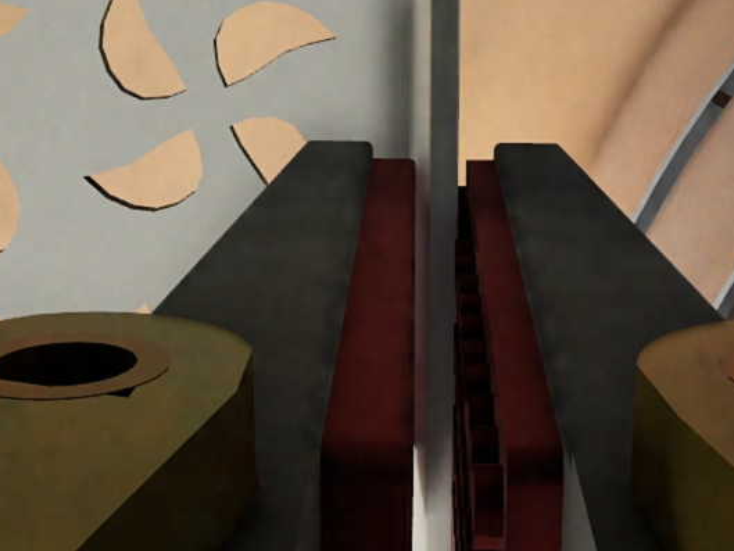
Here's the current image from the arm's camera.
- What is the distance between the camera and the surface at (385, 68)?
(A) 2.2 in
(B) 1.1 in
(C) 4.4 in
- C
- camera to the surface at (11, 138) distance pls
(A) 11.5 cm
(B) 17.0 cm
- A
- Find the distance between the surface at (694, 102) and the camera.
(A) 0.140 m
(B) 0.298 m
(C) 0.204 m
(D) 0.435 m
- B
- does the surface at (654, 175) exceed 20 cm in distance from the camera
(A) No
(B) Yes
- B
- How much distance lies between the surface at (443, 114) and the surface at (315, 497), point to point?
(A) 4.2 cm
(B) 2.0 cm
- A
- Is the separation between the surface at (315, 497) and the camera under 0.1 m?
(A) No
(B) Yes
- B
